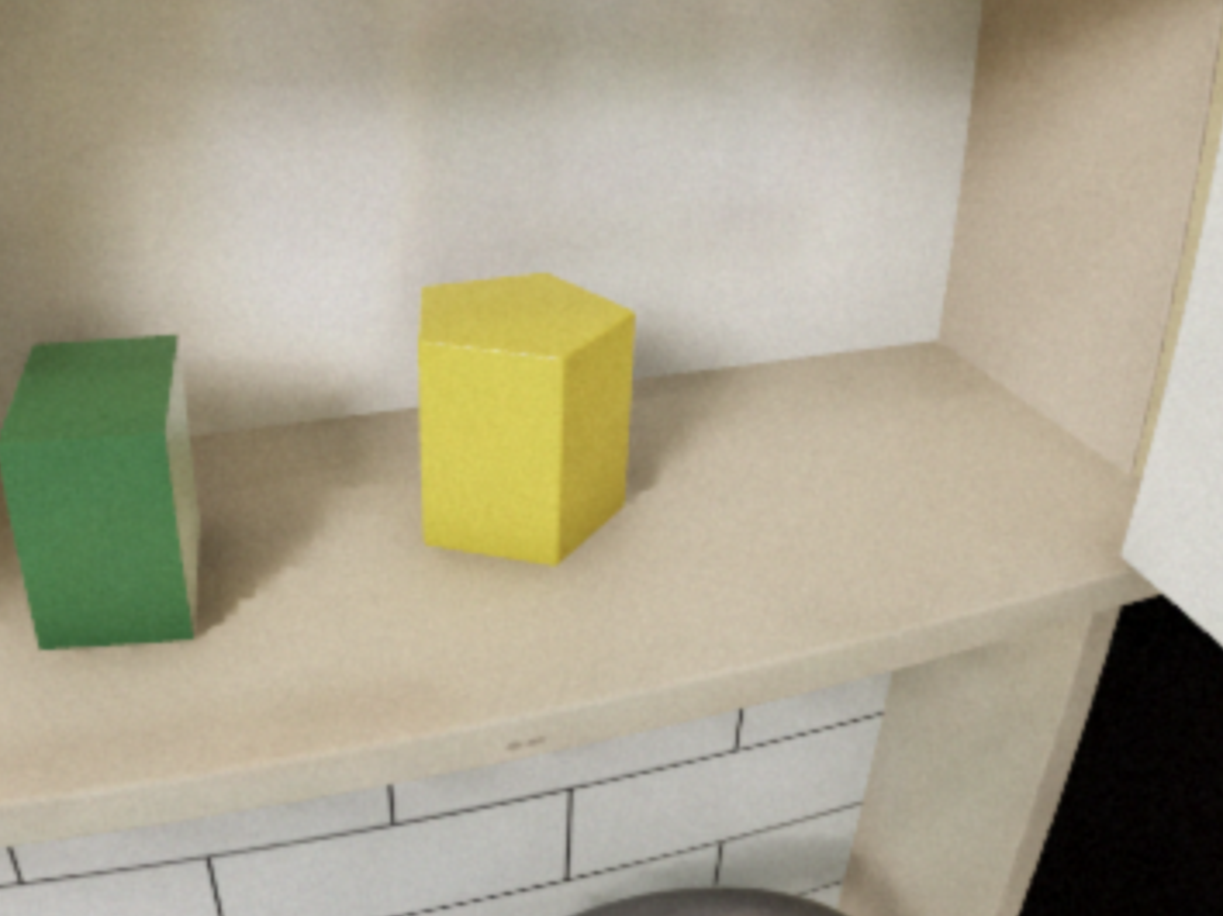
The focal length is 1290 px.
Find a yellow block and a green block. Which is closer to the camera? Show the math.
Yellow block: at (495, 406), depth ≈ 21.1 cm
Green block: at (95, 440), depth ≈ 17.9 cm
Comparison: 17.9 < 21.1
Closer to the camera: green block
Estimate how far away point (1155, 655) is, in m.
1.50
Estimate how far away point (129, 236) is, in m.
0.24
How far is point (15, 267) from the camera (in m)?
0.23
